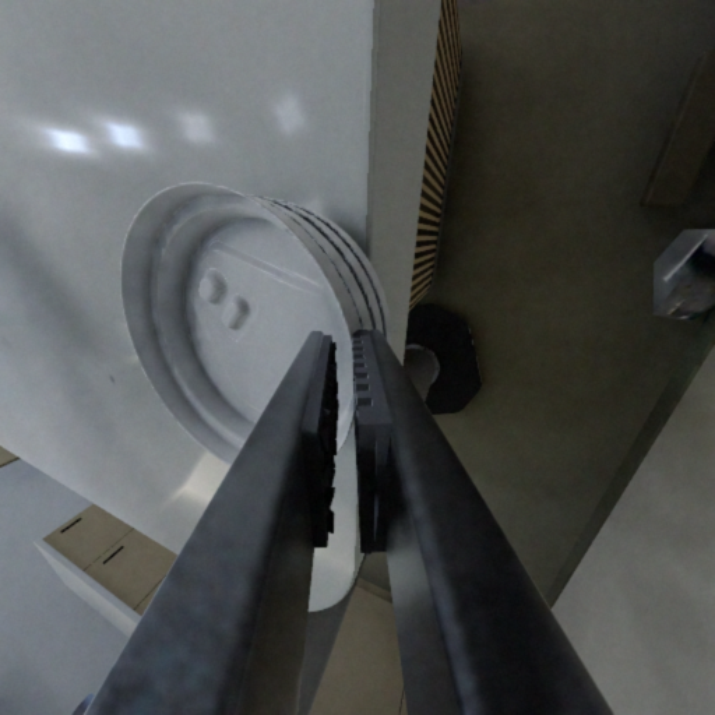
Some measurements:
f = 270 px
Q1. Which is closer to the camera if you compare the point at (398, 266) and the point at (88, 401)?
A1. the point at (398, 266)

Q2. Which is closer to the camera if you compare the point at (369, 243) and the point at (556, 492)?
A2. the point at (369, 243)

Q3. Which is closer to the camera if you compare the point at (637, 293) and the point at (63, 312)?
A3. the point at (63, 312)

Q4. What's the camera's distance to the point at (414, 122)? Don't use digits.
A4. twelve centimetres

